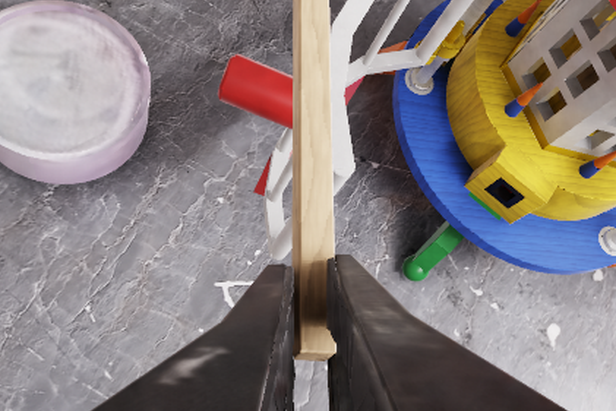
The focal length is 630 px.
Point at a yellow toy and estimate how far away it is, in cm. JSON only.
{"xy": [487, 120], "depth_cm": 29.3}
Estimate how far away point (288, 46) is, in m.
0.379
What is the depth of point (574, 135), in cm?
28.0
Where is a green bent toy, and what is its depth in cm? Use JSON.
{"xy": [433, 255], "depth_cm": 33.5}
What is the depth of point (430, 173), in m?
0.310
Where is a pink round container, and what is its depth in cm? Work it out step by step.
Pixel: (59, 101)
Edges: (54, 0), (54, 183)
Size in pixels = 183 − 0 = 183 px
Actual size ≈ 9.1 cm
Depth = focal length × actual size / size in pixels = 630 × 9.1 / 183 = 31.3 cm
